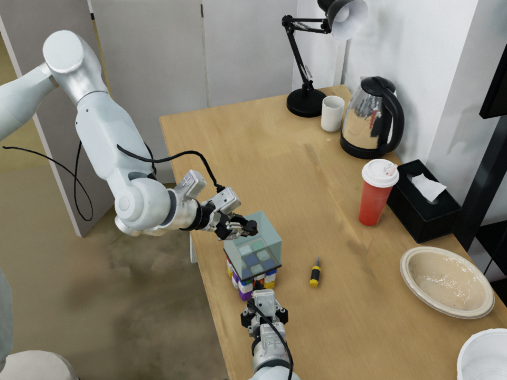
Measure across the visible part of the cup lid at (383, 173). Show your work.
True size ≈ 9.1 cm
Edge pixels: (361, 173), (398, 173)
Size in pixels = 398 - 361 = 37 px
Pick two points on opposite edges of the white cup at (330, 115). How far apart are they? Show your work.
True size ≈ 11.4 cm
Edge pixels: (328, 131), (334, 96)
Size in pixels = √((334 - 328)² + (131 - 96)²) = 36 px
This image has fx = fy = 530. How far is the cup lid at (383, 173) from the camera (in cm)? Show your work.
Distance = focal length · true size / size in pixels = 530 · 9.1 / 37 = 130.4 cm
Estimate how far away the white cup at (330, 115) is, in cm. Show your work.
Distance = focal length · true size / size in pixels = 530 · 11.4 / 36 = 167.8 cm
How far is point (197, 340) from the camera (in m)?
2.009
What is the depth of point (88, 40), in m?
1.972
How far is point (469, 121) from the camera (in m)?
1.417
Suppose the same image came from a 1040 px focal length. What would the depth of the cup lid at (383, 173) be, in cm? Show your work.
Distance = focal length · true size / size in pixels = 1040 · 9.1 / 37 = 255.8 cm
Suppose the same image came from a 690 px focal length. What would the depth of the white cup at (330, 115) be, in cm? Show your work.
Distance = focal length · true size / size in pixels = 690 · 11.4 / 36 = 218.5 cm
